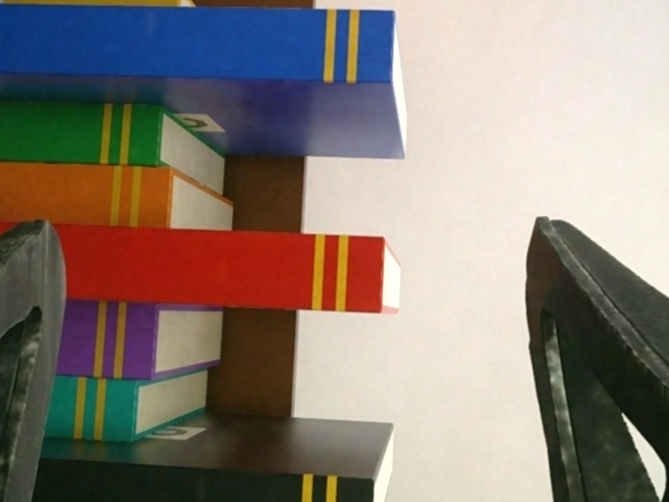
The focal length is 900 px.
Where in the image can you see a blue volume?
(298, 59)

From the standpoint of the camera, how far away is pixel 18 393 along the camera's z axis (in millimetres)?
133

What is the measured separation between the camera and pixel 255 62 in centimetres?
31.1

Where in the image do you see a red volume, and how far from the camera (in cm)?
(199, 263), 30.9 cm

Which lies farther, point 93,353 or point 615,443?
point 93,353

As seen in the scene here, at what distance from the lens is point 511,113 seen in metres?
0.690

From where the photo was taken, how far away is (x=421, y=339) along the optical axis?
67.5cm

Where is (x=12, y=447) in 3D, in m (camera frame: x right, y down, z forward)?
(-0.046, 0.028, 0.129)

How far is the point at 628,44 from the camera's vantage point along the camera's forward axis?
687mm

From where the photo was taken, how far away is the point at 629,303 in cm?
10.9

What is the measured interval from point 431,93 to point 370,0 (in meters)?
0.092

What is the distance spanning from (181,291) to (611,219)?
1.471 ft

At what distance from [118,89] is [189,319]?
0.368 feet

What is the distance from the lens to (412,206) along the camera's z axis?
2.259 ft

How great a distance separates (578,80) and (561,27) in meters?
0.045

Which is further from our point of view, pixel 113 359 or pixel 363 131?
pixel 363 131

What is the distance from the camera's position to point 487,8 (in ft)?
2.304

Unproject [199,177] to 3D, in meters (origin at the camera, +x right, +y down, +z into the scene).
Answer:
(-0.063, -0.034, 0.422)

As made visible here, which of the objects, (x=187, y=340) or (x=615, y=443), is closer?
(x=615, y=443)
